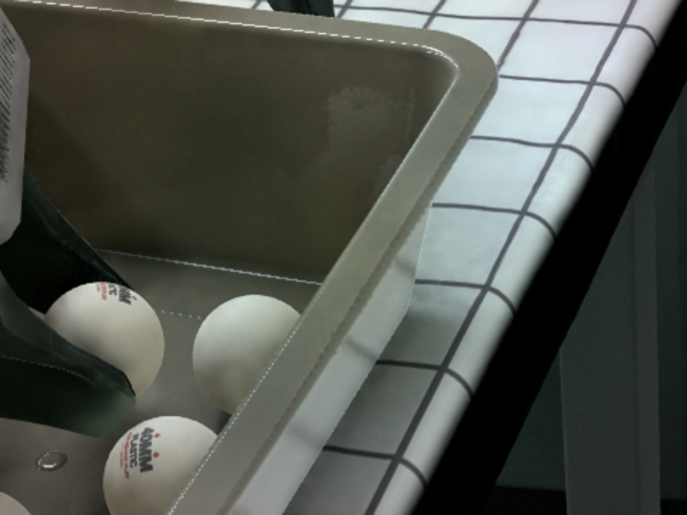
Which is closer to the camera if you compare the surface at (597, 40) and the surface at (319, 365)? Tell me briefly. The closer one is the surface at (319, 365).
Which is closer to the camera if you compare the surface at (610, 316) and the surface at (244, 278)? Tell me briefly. The closer one is the surface at (244, 278).
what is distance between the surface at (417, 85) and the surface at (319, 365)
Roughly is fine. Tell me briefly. Estimated: 7 in.
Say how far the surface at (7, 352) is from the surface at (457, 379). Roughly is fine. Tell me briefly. Approximately 6 in.
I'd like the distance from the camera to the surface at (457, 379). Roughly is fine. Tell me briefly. Approximately 31 in.
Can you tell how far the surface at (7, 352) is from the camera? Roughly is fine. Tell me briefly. Approximately 27 in.
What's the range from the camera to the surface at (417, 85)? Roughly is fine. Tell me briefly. The depth is 31 in.
